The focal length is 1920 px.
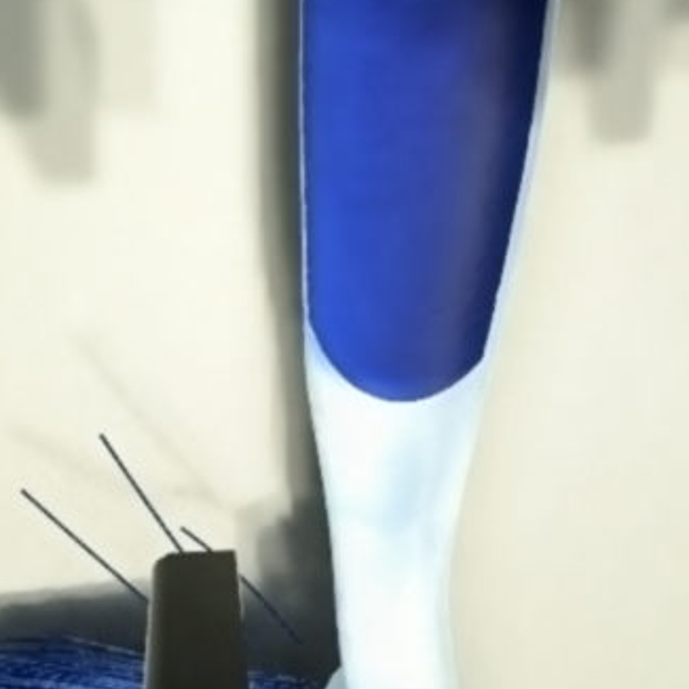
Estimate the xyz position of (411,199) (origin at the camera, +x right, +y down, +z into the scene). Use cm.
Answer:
(0.7, -1.5, 19.6)

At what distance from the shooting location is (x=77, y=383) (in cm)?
23.7

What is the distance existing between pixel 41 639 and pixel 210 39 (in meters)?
0.086

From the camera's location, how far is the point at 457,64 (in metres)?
0.189

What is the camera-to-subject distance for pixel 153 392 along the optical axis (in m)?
0.239

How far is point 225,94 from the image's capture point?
0.220 meters

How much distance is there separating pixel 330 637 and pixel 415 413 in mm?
63

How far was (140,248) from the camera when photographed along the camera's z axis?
0.751 feet

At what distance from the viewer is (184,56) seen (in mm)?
217

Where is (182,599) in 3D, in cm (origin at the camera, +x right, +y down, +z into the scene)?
(-1.3, 2.0, 15.0)

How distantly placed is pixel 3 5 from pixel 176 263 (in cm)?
3.8

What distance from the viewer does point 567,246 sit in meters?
0.236

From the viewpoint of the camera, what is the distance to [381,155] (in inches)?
7.65

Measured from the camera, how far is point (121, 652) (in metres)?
0.253

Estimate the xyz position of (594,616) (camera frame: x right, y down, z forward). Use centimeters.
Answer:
(3.4, 3.7, 26.6)
